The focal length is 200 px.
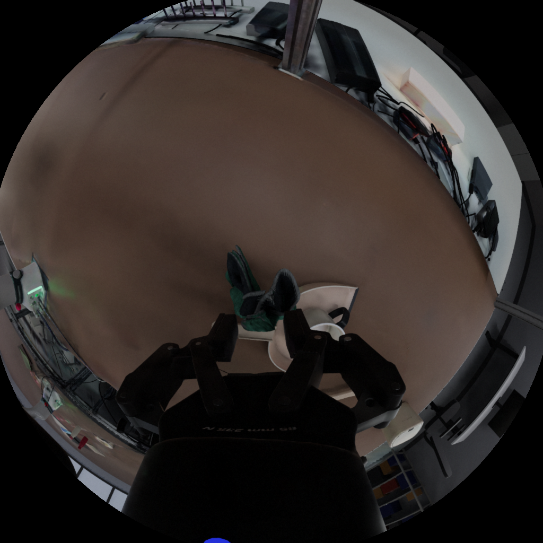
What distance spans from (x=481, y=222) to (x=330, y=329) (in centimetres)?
64.8

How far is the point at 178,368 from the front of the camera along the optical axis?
0.105 metres

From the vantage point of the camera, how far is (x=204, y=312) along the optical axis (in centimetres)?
40.7

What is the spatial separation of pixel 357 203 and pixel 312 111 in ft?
0.755

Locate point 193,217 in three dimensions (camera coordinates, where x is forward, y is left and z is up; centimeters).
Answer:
(36.4, 15.8, 10.9)

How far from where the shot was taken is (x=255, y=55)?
27.5cm

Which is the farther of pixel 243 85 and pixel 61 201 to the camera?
pixel 61 201

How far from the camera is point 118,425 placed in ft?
1.980

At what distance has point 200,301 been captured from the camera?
401 millimetres

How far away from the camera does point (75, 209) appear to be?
33.7 centimetres

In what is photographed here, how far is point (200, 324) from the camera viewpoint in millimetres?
412

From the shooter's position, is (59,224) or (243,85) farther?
(59,224)

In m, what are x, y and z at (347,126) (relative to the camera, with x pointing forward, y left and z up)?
(0.329, -0.168, 0.323)

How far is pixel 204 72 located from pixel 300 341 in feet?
1.941

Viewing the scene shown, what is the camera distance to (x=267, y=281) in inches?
15.60

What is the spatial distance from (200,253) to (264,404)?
354 mm
